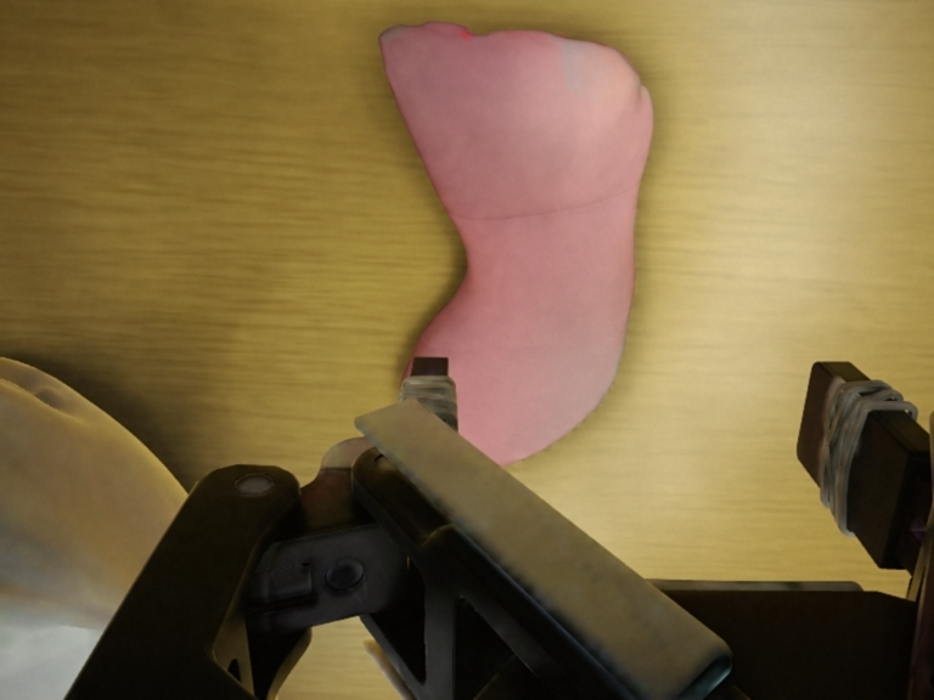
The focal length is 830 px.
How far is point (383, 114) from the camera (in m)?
0.27
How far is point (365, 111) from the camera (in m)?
0.27
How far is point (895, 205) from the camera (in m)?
0.28
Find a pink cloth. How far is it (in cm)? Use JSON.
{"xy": [511, 162], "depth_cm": 24.0}
